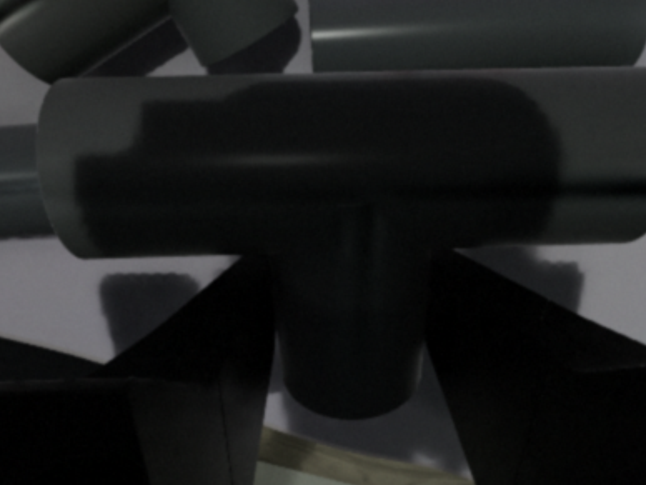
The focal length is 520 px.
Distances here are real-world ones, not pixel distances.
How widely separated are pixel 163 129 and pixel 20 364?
10.37 inches

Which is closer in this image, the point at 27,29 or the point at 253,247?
the point at 253,247

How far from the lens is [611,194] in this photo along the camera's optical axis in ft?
0.257

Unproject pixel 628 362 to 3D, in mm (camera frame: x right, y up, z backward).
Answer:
(36, -14, -61)

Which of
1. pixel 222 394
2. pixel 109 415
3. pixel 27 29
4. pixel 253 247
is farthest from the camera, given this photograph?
pixel 27 29

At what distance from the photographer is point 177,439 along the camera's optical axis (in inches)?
1.84

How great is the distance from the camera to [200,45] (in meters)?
0.141

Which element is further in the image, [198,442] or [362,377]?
[362,377]

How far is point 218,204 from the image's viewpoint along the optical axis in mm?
76

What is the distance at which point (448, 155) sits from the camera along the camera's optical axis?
0.248 ft

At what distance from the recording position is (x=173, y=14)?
0.457 feet

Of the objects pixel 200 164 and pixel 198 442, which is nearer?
pixel 198 442

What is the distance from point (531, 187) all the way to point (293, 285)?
1.58 inches

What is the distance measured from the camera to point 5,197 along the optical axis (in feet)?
0.497

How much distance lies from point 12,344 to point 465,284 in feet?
0.943

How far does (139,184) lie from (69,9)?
8.4 centimetres

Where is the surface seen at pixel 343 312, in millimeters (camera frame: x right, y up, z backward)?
(3, -12, -86)

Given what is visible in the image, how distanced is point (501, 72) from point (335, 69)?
70 mm

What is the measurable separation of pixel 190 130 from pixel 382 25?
8.5cm

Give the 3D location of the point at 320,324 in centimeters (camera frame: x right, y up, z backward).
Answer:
(0.0, -1.4, -8.9)

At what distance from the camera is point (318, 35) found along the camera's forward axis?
0.141m

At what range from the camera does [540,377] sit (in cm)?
6.4

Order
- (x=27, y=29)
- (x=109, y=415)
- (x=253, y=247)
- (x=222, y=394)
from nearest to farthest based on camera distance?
(x=109, y=415)
(x=222, y=394)
(x=253, y=247)
(x=27, y=29)
